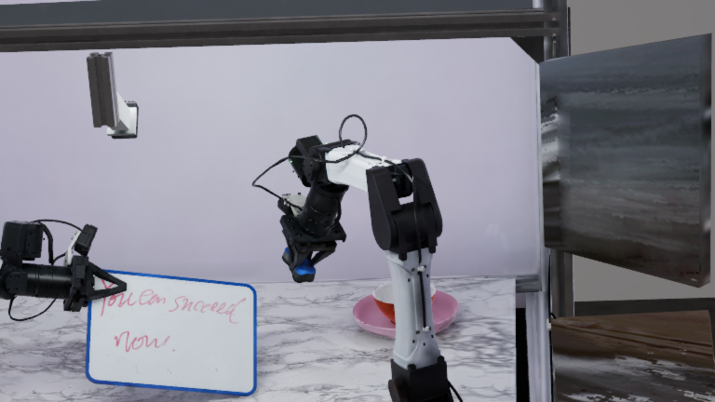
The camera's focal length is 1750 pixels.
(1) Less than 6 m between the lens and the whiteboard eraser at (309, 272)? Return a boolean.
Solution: true
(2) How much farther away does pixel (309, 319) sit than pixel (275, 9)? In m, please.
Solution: about 0.98 m
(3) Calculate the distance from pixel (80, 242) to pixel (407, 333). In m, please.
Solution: about 0.67 m
